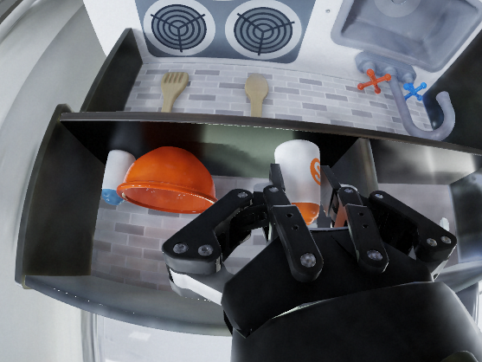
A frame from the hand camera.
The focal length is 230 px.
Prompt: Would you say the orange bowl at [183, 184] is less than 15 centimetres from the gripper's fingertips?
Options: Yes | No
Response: Yes

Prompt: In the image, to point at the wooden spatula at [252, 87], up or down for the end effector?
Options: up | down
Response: up

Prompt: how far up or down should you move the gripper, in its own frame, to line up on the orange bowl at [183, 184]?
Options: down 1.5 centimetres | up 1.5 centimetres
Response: down 1.5 centimetres

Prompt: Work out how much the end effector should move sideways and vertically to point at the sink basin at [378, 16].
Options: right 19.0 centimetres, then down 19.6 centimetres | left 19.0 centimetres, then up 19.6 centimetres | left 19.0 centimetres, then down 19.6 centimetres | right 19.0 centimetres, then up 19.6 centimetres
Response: right 19.0 centimetres, then up 19.6 centimetres

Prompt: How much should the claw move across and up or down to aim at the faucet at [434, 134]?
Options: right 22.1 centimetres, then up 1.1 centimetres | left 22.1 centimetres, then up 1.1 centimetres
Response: right 22.1 centimetres, then up 1.1 centimetres

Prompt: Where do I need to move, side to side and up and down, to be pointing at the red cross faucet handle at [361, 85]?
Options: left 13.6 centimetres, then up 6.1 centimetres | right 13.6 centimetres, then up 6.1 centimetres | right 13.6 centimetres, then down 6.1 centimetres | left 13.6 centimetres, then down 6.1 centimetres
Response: right 13.6 centimetres, then up 6.1 centimetres

